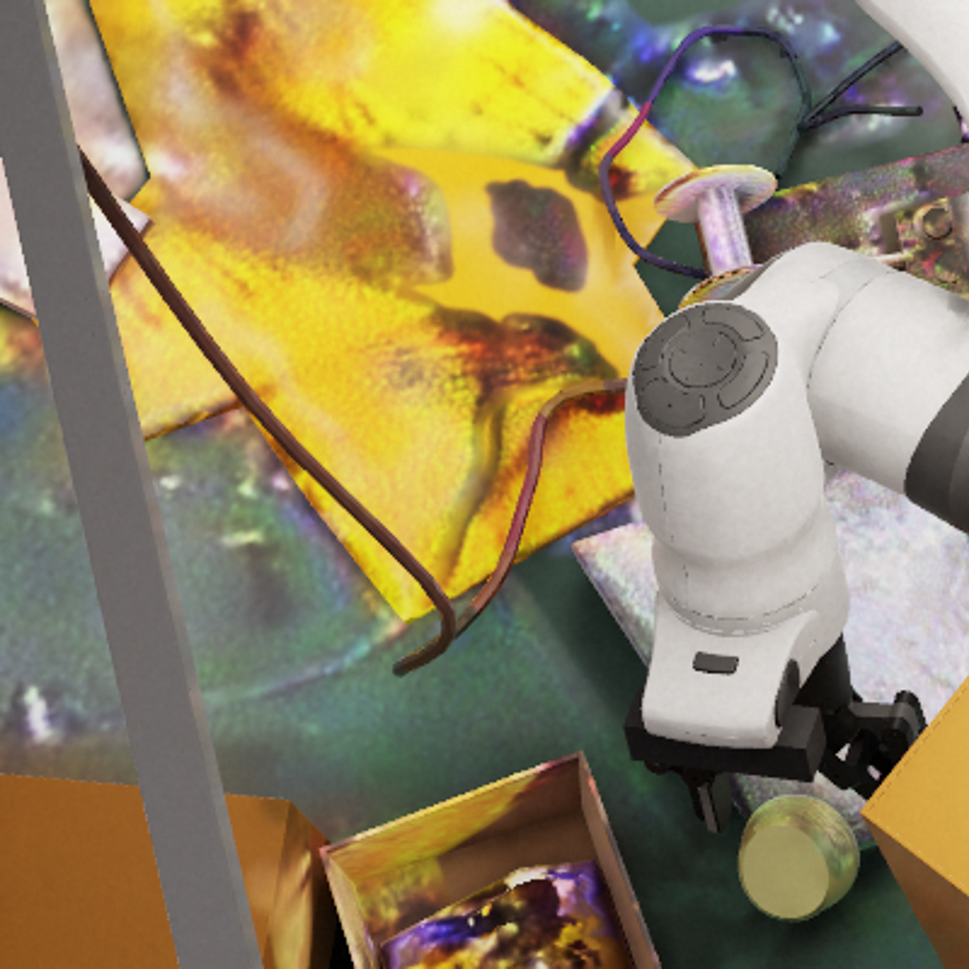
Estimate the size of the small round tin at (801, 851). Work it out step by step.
True span ≈ 6.4 cm
Opposite edges: (744, 890), (847, 821)
Apparent span = √((847 - 744)² + (890 - 821)²) = 124 px
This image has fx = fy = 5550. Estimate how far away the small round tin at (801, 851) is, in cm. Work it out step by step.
Distance from the camera = focal length × true span / apparent span = 5550 × 6.4 / 124 = 286.5 cm
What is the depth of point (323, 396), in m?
2.925
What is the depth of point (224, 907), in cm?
193.3
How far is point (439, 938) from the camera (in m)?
2.783
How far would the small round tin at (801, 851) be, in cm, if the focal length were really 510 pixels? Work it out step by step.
Distance from the camera = focal length × true span / apparent span = 510 × 6.4 / 124 = 26.3 cm
